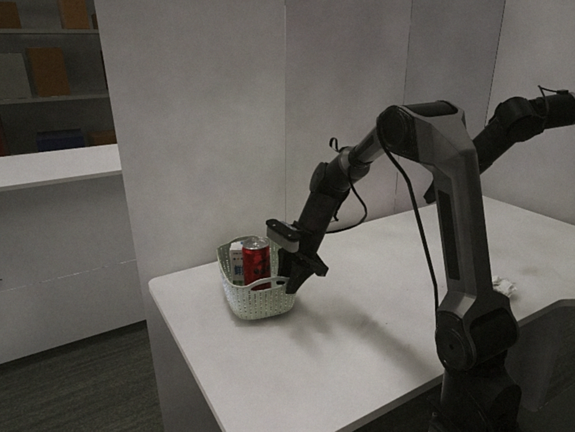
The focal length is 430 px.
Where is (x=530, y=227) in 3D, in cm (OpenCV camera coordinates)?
(73.6, 3.5, 128.0)

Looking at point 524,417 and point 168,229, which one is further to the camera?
point 168,229

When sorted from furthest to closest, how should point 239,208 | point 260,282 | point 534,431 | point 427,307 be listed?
point 239,208 > point 427,307 > point 260,282 > point 534,431

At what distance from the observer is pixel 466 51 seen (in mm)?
1340

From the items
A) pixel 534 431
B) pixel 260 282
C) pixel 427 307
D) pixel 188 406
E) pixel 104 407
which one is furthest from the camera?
pixel 104 407

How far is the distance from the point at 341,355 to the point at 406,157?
0.405 metres

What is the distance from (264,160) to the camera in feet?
3.671

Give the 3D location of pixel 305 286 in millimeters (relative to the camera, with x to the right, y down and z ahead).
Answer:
(43, 163, 1003)

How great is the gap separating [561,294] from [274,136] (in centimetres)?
76.6

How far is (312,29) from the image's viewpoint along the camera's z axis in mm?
1063

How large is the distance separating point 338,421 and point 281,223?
0.337 m

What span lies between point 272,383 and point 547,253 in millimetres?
843

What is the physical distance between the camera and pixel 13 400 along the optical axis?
67.32 inches

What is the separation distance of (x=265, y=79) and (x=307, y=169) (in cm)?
26.9

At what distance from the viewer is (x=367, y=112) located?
4.007 ft

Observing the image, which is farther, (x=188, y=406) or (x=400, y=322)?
(x=188, y=406)

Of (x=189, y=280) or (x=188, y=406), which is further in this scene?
(x=188, y=406)

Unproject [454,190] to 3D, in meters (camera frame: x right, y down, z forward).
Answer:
(0.203, -0.031, 0.517)

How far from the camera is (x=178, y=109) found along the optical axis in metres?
0.973

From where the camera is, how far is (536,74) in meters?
1.311

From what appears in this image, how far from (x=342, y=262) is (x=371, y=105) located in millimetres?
459

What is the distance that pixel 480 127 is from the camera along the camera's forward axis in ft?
4.892

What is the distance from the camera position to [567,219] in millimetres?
1307
